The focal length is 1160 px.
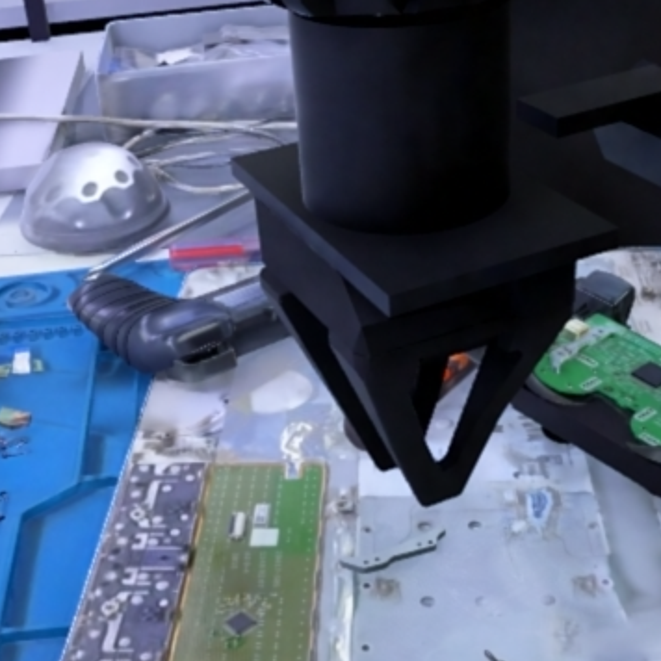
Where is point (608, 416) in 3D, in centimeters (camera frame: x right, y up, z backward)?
(9.8, -3.1, -41.4)

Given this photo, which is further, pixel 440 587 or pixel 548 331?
pixel 440 587

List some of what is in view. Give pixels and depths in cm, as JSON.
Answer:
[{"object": "black ribbed grip", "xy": [162, 336], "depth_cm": 49.9}]

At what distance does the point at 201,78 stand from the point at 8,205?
0.157 metres

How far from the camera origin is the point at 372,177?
0.948 ft

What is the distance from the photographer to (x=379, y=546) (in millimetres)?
400

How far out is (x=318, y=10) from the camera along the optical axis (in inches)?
10.48

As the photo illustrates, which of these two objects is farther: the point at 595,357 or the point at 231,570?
the point at 595,357

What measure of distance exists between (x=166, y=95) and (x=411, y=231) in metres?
0.514

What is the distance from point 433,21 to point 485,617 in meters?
0.191

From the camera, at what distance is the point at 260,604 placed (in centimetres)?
37.9

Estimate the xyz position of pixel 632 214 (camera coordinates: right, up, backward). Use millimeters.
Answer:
(321, 124, -1243)

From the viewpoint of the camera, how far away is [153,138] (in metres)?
0.793

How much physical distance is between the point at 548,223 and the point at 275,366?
229mm

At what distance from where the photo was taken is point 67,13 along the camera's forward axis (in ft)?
3.432

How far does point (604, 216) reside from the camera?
4.067 feet

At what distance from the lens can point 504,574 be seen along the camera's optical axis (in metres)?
0.384
